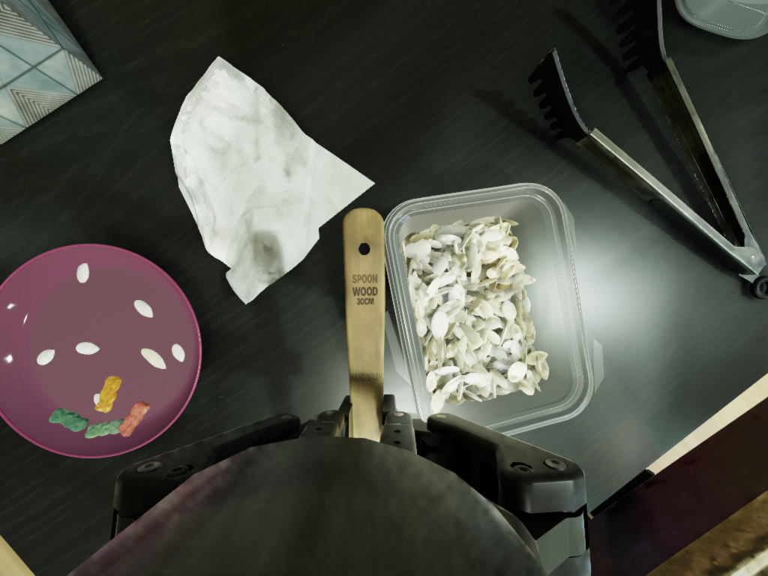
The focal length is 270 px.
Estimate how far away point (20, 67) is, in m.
0.212
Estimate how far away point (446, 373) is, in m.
0.230
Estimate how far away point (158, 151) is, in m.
0.252
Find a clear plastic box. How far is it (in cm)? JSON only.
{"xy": [543, 315], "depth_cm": 22.5}
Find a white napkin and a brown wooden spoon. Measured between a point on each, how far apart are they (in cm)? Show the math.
White napkin: pixel (245, 145), depth ≈ 24.4 cm
Brown wooden spoon: pixel (370, 405), depth ≈ 15.0 cm
Gap in the image plane ≈ 22.6 cm
Depth gap = 24.4 - 15.0 = 9.4 cm
Distance = sqrt(gap in the image plane^2 + depth gap^2) = sqrt(22.6^2 + 9.4^2) = 24.5 cm
